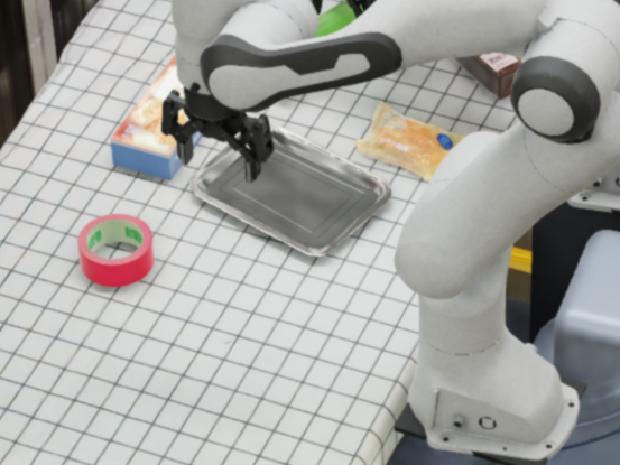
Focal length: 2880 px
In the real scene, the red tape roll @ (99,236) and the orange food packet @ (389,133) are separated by 1.5 feet, point to point.
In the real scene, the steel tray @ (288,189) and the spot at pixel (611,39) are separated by 3.0 feet, point to point.
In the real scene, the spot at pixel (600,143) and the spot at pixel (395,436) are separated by 2.1 feet, point to point.
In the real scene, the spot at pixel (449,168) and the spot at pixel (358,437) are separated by 1.4 feet, point to point.
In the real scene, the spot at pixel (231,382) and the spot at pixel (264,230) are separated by 0.9 feet, point to point.
